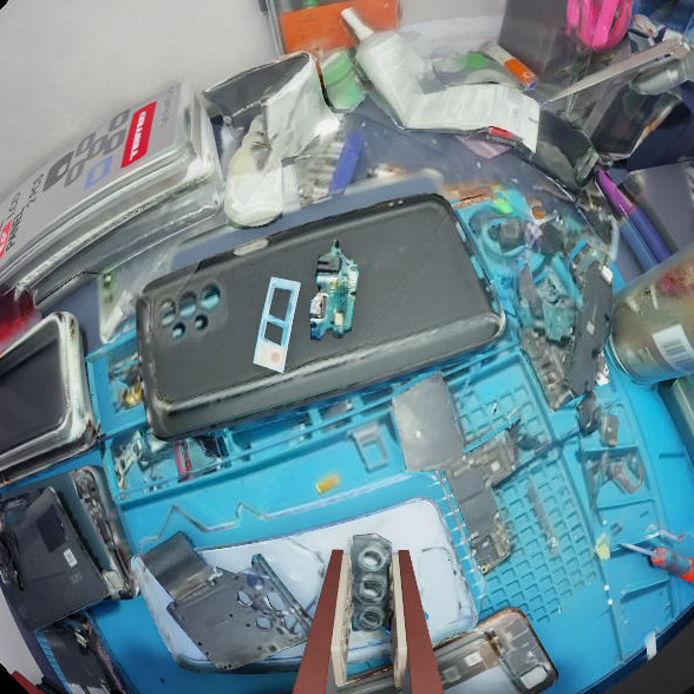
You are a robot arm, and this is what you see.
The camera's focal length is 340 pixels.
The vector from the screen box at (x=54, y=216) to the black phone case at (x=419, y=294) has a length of 0.212 m.
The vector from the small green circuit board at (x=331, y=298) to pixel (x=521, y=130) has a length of 0.169 m.
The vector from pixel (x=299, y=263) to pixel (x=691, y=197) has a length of 0.259 m.
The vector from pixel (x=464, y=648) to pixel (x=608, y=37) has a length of 0.333 m.
